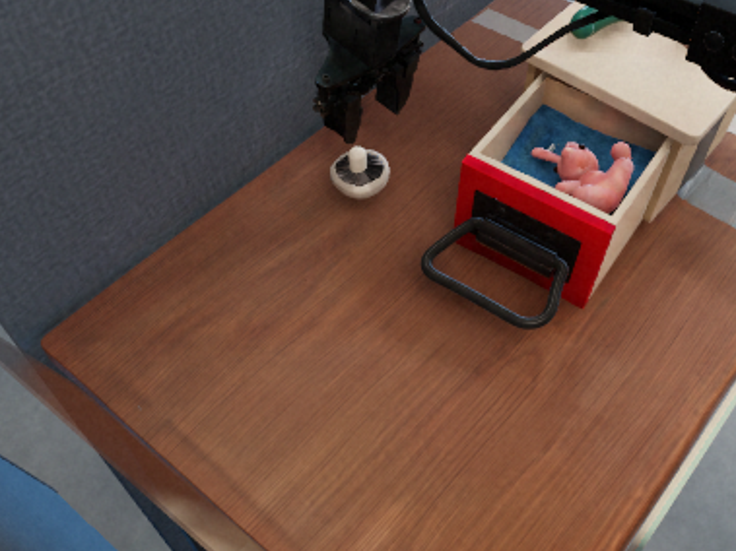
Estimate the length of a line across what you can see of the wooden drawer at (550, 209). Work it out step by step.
True span ~ 13.8 cm
Edges: (462, 162), (622, 248)
Span in the image = sqrt((622 - 462)**2 + (248 - 162)**2) = 182 px
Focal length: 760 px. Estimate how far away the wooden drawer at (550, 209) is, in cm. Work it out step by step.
Distance from the camera = focal length * true span / span in the image = 760 * 13.8 / 182 = 57.6 cm
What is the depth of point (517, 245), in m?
0.53
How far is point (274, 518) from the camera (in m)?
0.47
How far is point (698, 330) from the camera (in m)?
0.56
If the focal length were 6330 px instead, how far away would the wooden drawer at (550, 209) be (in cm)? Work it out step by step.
Distance from the camera = focal length * true span / span in the image = 6330 * 13.8 / 182 = 480.0 cm
